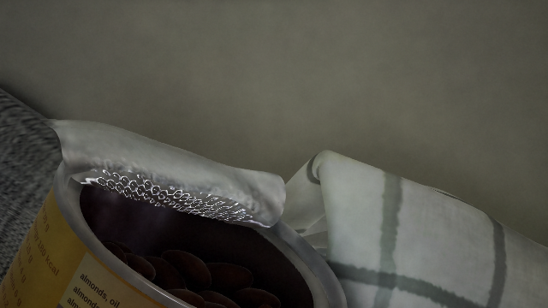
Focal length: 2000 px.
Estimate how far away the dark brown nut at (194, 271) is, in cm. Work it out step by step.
Actual size ≈ 1.5 cm
Edges: (171, 249), (209, 286)
Apparent size = sqrt((209 - 171)^2 + (286 - 249)^2) = 53 px
Distance = focal length * actual size / apparent size = 2000 * 1.5 / 53 = 56.6 cm
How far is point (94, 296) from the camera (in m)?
0.496
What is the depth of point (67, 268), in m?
0.502
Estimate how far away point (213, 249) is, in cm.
57.3
